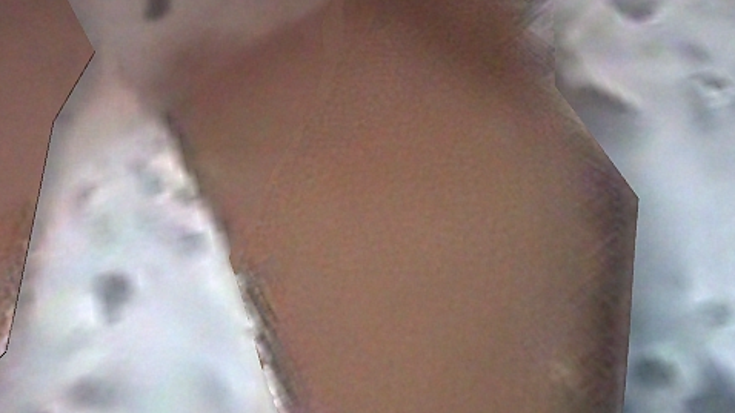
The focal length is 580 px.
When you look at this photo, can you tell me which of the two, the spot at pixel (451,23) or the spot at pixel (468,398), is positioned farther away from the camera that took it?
The spot at pixel (451,23) sits farther back.
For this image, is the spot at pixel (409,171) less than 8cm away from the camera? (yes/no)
No
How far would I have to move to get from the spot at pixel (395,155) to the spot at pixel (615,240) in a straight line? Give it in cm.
Around 5.5cm, point to point.
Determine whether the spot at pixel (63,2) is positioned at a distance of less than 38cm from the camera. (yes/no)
Yes
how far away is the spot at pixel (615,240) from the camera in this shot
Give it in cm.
15.7cm or so.
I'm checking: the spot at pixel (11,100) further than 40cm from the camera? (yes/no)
No
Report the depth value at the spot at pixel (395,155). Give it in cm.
The depth is 17.1cm.
